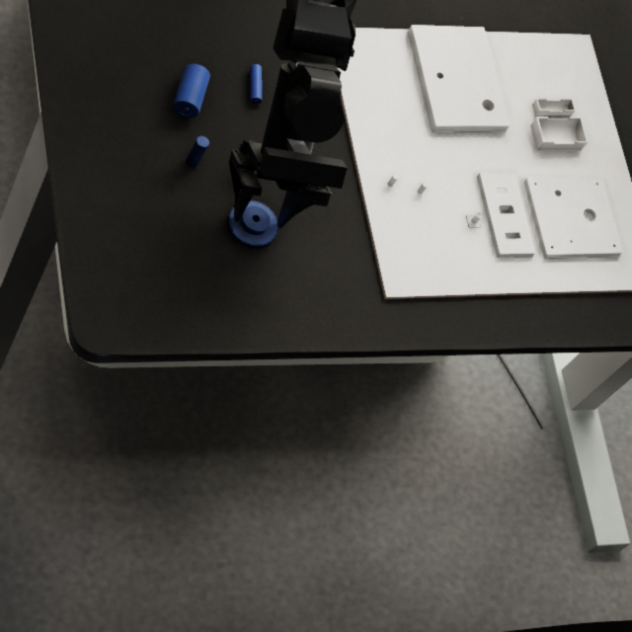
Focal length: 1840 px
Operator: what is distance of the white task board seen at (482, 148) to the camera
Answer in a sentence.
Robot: The distance from the camera to the white task board seen at (482, 148) comes out to 7.7 feet.
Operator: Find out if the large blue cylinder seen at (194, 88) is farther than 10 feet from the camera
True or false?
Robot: false
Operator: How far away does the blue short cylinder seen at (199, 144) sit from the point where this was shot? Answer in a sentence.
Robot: The blue short cylinder seen at (199, 144) appears at a camera distance of 7.1 feet.
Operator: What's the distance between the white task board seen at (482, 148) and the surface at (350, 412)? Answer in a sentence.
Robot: The actual distance between the white task board seen at (482, 148) and the surface at (350, 412) is close to 3.1 feet.
